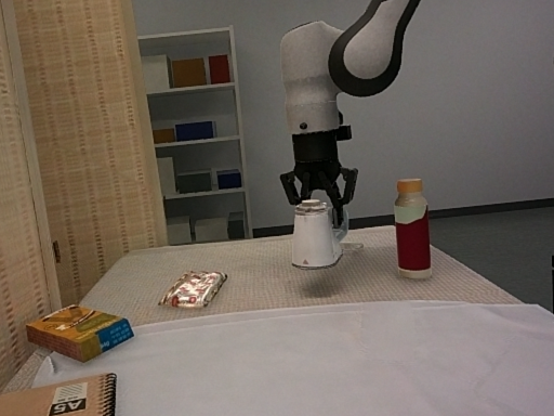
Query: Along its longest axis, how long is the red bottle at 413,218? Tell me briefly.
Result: Best guess, 14.8 cm.
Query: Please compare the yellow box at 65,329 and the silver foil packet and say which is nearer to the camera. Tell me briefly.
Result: Should be the yellow box.
